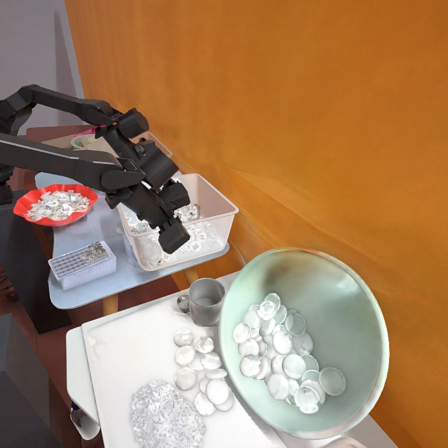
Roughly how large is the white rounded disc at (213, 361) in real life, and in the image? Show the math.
True size ≈ 4.5 cm
Edges: (200, 361), (221, 361)
Size in pixels = 221 - 200 = 21 px
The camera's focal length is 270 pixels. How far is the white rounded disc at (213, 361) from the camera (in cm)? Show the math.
Distance from the camera = focal length × true size / size in pixels = 270 × 4.5 / 21 = 57.9 cm
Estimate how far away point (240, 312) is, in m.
0.63
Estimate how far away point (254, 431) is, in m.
0.49
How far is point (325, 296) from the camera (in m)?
0.56
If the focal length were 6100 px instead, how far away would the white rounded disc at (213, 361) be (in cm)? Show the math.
Distance from the camera = focal length × true size / size in pixels = 6100 × 4.5 / 21 = 1307.1 cm
